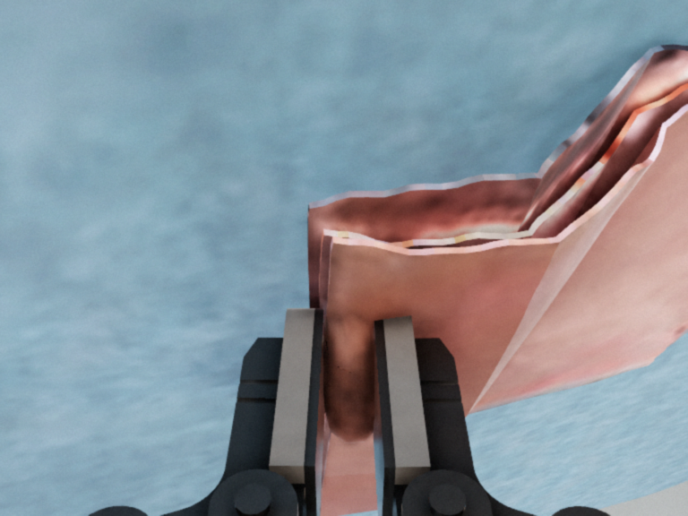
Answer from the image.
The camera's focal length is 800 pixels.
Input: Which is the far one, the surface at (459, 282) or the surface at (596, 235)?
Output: the surface at (596, 235)
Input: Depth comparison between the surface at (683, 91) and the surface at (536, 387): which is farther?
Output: the surface at (536, 387)
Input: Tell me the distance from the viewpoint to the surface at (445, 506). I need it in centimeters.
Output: 10.6 centimetres
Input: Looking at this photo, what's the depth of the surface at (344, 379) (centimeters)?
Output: 13.7 centimetres
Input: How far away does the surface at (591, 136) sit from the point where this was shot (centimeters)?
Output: 14.7 centimetres
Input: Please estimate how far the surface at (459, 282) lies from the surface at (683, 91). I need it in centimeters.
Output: 6.0 centimetres
